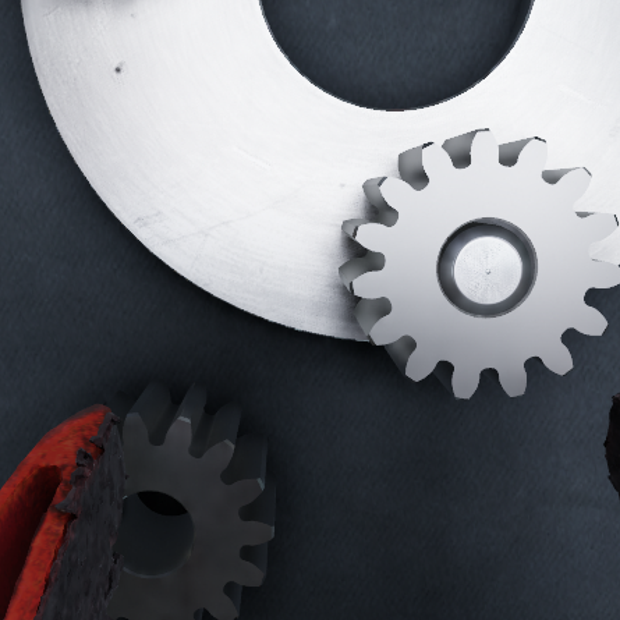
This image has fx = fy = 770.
The distance from the camera to the gear seen at [392, 279] comes out to 11.9 centimetres.
Between the point at [484, 388] and the point at [218, 435], the lens is nearest to the point at [218, 435].
As the crow flies, the point at [218, 435] to the point at [275, 272] is 3.2 centimetres.
